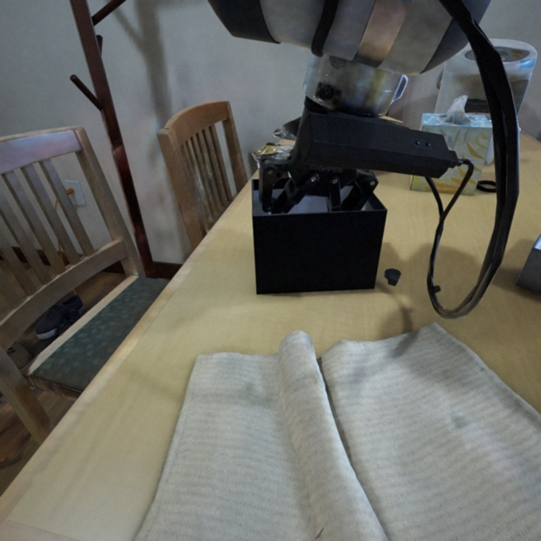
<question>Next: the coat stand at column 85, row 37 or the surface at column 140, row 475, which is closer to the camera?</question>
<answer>The surface at column 140, row 475.</answer>
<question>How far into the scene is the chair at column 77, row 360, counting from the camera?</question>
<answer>30.0 inches.</answer>
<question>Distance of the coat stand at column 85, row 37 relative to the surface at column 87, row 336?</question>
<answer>32.4 inches.</answer>
